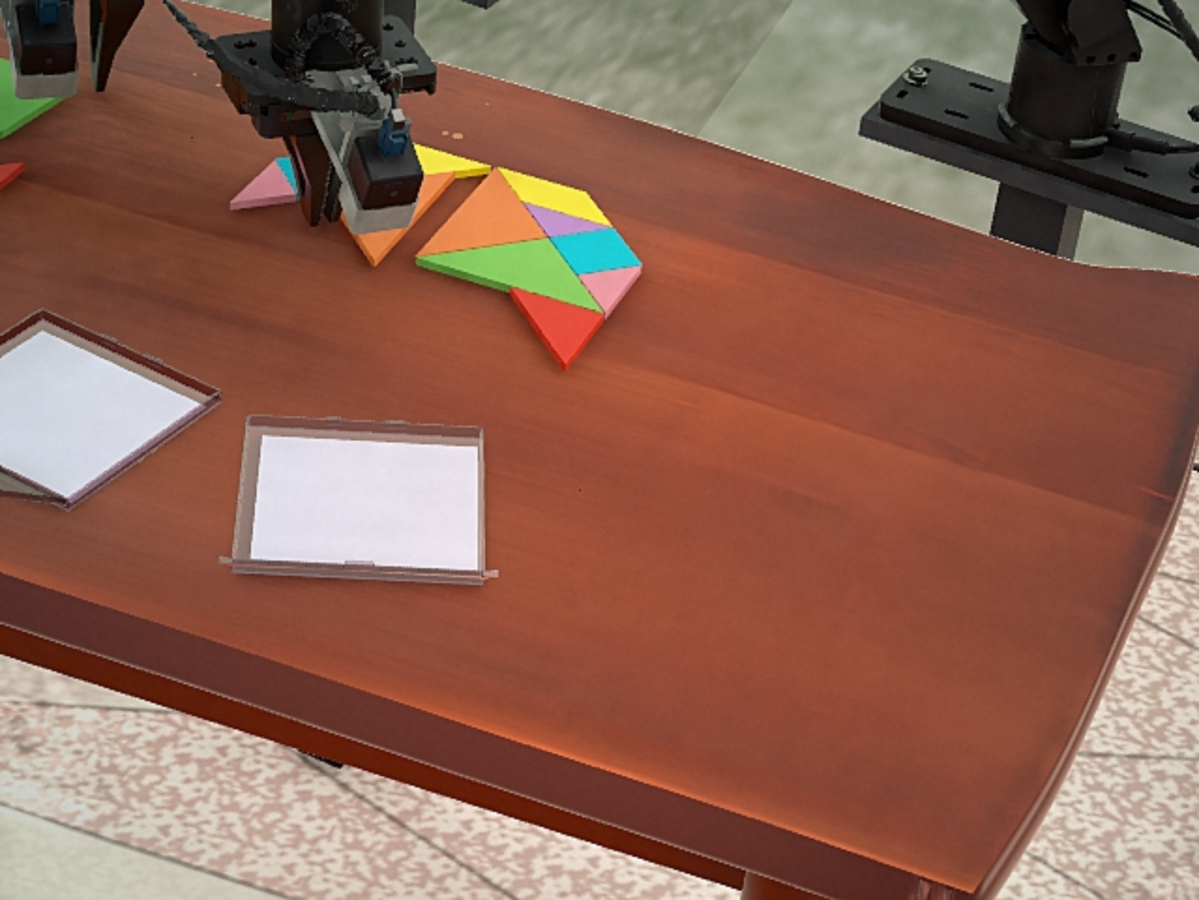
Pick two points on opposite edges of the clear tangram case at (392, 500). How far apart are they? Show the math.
Real size ~ 11.5 cm
Endpoints: (238, 492), (484, 505)
Apparent size = sqrt((484 - 238)**2 + (505 - 492)**2) = 246 px
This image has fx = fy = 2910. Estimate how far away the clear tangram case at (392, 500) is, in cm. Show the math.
Depth = focal length * real size / apparent size = 2910 * 11.5 / 246 = 136.0 cm
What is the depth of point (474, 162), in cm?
161.6
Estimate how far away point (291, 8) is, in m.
1.459
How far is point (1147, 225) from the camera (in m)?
1.633
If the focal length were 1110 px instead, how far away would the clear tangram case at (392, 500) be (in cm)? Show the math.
Depth = focal length * real size / apparent size = 1110 * 11.5 / 246 = 51.9 cm
